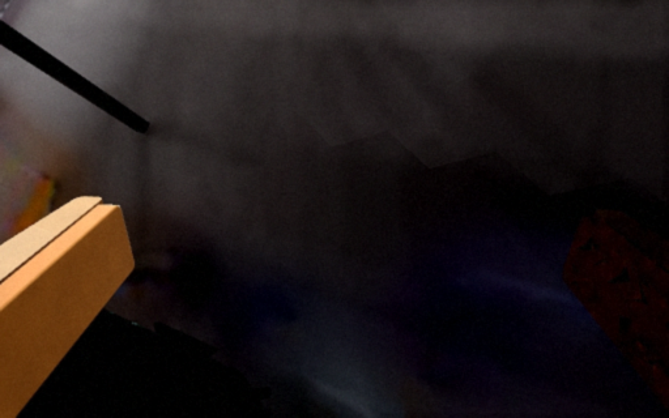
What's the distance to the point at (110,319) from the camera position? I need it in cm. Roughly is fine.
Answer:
78
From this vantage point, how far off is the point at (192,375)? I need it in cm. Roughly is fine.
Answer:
69
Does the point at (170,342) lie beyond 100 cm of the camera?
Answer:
no
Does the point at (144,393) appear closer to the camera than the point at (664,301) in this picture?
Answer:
no
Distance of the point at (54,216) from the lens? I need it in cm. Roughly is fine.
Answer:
6
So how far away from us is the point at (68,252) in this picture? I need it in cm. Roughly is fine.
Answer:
5
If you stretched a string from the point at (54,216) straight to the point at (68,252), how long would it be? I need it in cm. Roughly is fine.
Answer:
1
